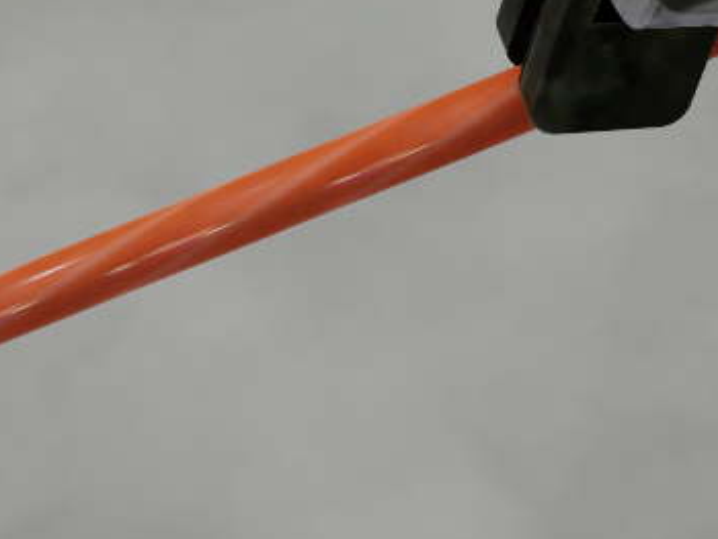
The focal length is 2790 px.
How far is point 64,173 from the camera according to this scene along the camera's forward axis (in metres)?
0.496

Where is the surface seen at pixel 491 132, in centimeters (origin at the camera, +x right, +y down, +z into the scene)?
(1.7, -1.8, 35.5)

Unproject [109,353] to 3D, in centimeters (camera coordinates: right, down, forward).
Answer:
(-4.1, 1.4, 46.2)

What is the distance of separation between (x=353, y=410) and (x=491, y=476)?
2.7 centimetres

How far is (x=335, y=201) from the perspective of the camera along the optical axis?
1.174 feet

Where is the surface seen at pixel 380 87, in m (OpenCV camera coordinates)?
(0.004, -0.033, 0.498)

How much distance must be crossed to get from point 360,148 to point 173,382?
0.355 ft

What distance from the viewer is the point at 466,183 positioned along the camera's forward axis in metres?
0.476

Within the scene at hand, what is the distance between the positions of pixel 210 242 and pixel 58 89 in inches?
6.35

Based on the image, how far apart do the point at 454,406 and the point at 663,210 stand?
2.09 inches

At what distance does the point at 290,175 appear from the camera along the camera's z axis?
1.171ft

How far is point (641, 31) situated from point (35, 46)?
0.207m

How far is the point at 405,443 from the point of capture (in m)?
0.436

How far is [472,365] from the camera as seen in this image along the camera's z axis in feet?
1.462

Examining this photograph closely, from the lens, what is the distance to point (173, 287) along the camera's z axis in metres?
0.470

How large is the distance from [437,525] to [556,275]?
5.4 cm

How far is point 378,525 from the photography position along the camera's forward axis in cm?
42.5

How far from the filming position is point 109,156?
19.56 inches
